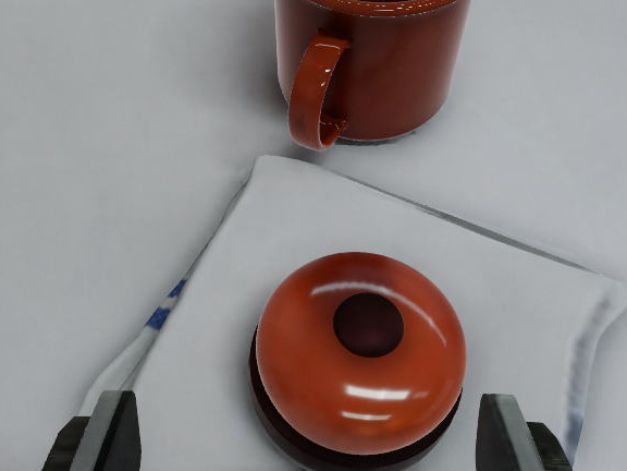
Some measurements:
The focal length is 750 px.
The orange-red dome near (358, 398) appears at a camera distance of 210 mm.
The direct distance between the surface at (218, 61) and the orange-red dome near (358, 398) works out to 203 mm.
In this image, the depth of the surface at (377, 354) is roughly 214 mm.
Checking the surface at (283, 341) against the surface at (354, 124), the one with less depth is the surface at (283, 341).
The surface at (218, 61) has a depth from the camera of 356 mm.
